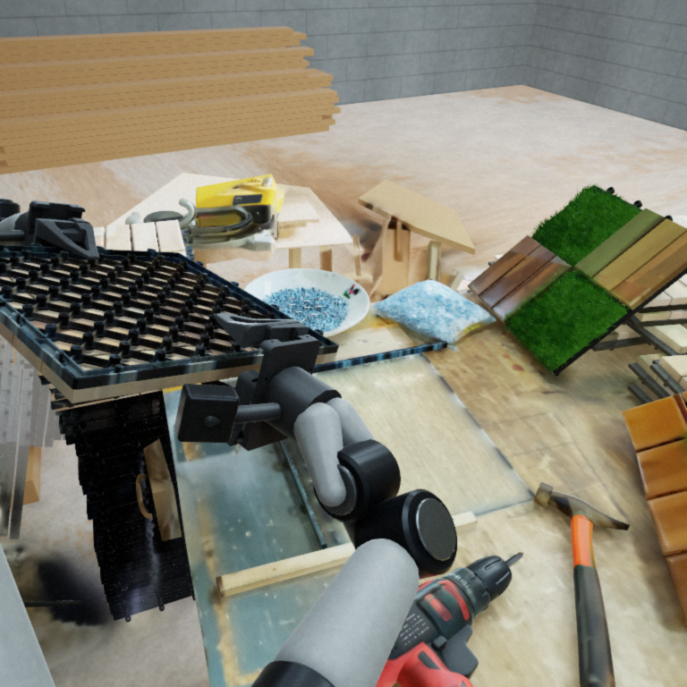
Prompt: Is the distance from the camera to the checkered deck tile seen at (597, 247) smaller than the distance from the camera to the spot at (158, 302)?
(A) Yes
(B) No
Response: (B)

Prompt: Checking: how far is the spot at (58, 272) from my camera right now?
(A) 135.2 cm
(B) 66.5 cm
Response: (B)

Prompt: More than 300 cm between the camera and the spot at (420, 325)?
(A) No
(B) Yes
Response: (A)

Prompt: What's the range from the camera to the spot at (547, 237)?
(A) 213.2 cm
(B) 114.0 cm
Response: (B)

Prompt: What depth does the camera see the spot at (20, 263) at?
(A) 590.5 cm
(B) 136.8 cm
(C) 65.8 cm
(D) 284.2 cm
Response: (C)

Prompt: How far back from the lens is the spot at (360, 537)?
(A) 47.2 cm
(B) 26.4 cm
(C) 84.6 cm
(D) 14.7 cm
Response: (A)

